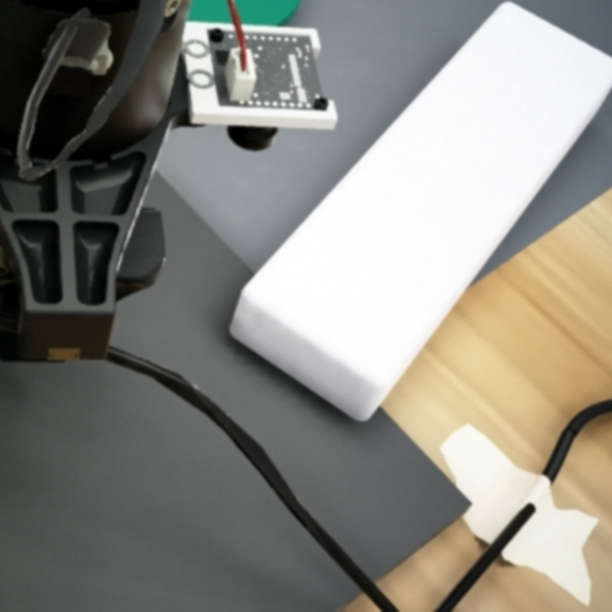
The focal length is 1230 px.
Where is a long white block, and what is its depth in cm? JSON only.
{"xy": [465, 177], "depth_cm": 43.5}
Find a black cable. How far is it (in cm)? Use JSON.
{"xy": [594, 409], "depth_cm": 40.8}
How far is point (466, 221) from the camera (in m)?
0.422
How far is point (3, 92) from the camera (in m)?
0.275
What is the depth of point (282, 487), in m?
0.330
